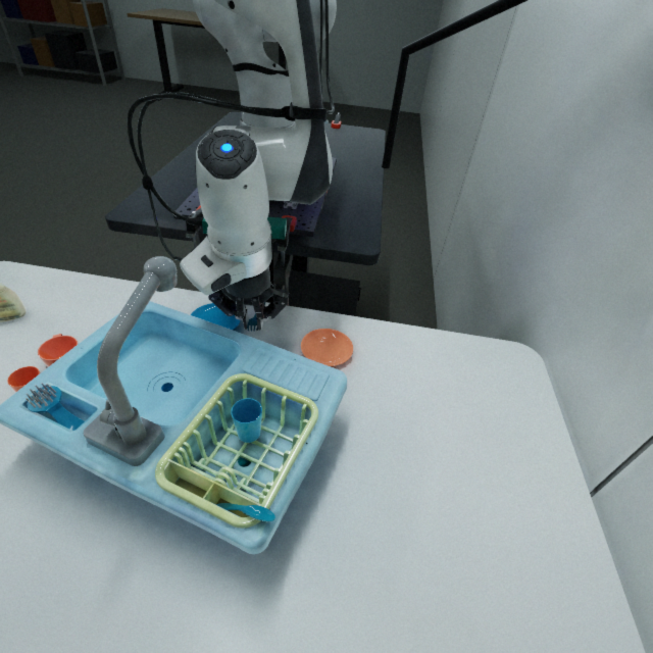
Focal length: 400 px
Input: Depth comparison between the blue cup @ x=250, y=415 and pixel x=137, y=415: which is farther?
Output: The blue cup @ x=250, y=415
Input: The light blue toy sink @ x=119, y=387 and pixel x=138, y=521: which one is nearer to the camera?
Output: The light blue toy sink @ x=119, y=387
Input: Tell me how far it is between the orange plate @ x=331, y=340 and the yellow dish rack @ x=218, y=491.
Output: 37.7 centimeters
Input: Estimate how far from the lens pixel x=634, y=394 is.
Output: 52.7 centimeters
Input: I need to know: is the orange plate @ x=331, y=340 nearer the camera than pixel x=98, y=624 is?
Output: Nope
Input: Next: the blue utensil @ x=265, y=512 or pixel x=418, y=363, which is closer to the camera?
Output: The blue utensil @ x=265, y=512
